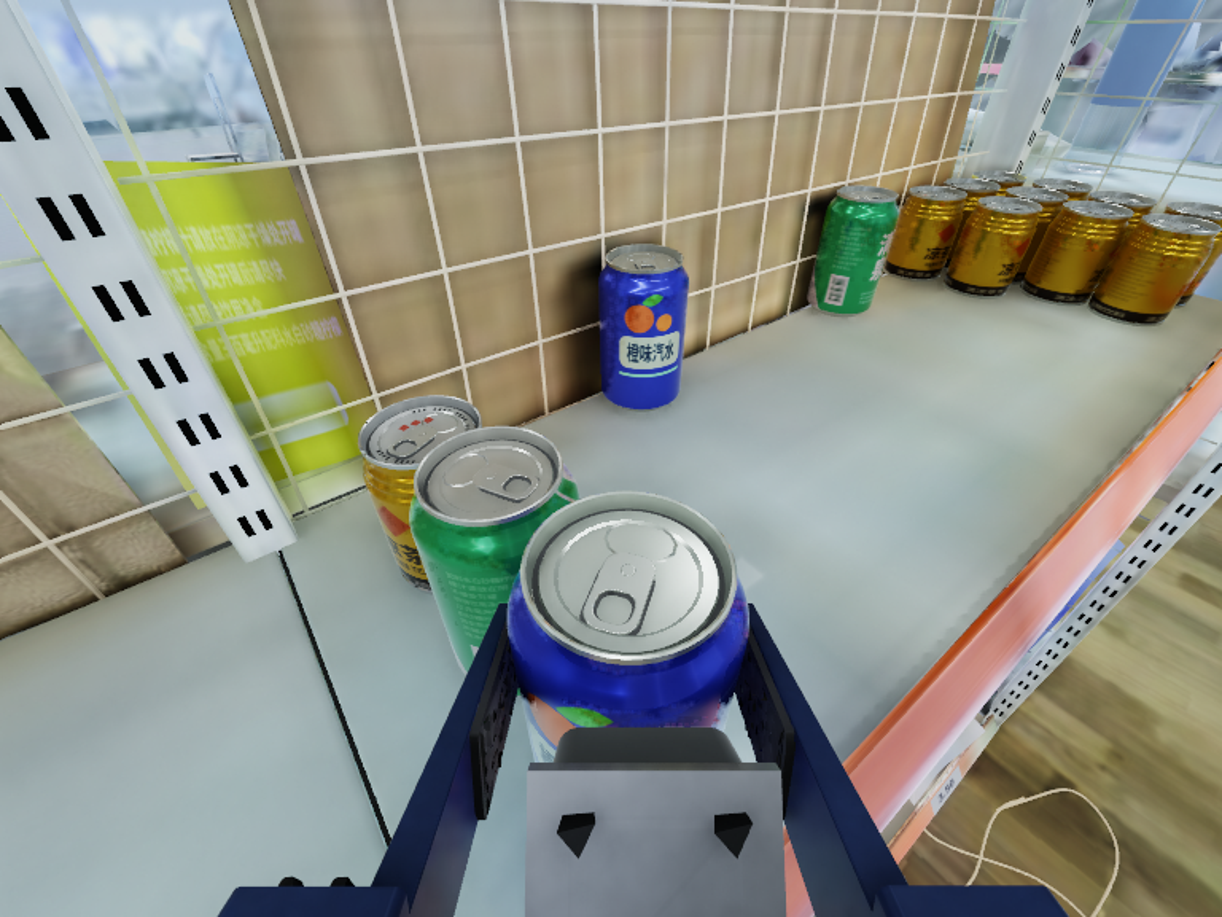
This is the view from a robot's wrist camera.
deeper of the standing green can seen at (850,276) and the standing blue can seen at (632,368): standing green can
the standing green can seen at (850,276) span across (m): 0.065
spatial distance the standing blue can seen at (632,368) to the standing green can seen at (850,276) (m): 0.279
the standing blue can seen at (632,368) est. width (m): 0.063
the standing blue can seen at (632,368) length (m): 0.126
